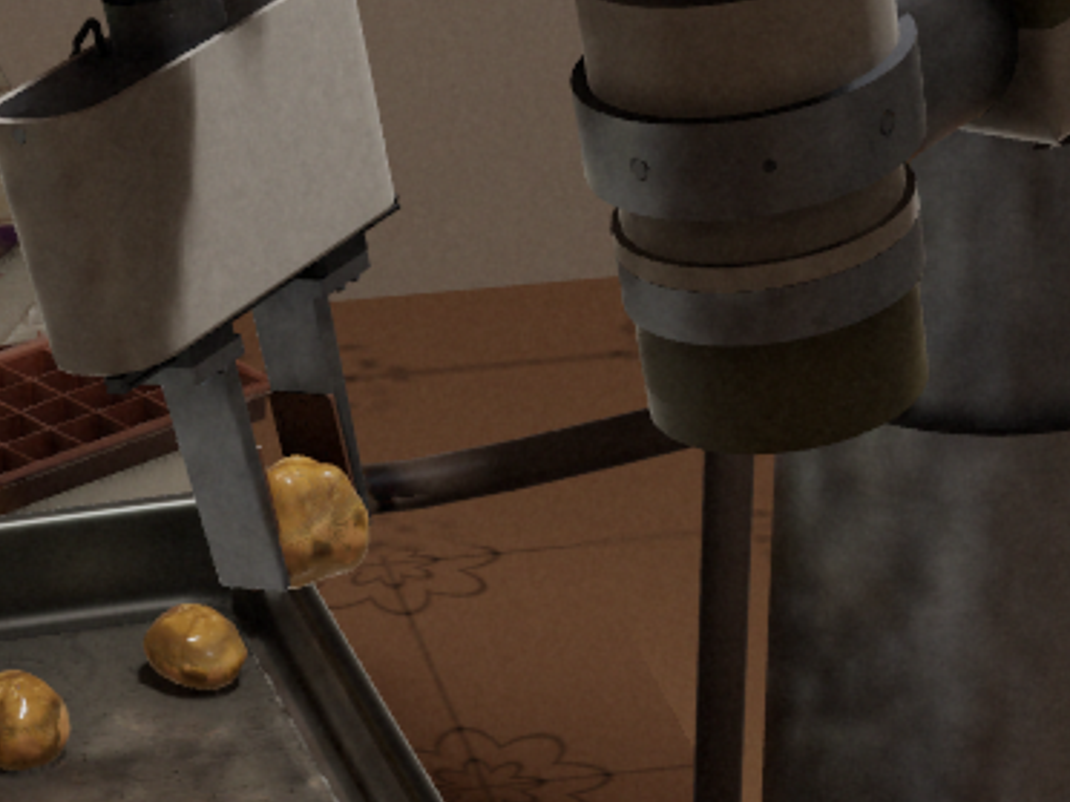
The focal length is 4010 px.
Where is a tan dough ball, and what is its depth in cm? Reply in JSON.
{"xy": [297, 484], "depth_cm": 128.5}
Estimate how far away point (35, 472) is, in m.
1.936
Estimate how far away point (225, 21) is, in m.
1.229
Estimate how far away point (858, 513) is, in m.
1.560
